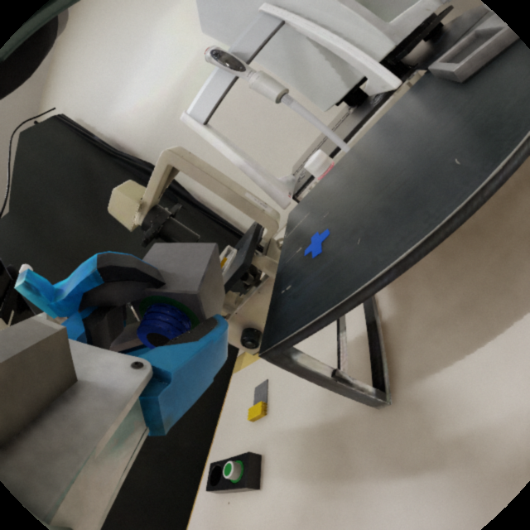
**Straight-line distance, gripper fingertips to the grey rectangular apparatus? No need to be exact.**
14 inches.

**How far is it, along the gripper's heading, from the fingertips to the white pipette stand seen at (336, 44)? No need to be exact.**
6 inches.

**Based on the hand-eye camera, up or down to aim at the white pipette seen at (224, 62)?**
Up.

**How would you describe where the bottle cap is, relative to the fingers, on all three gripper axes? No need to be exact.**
Right 6 inches; up 7 inches; forward 7 inches.

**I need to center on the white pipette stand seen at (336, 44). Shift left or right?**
Right.

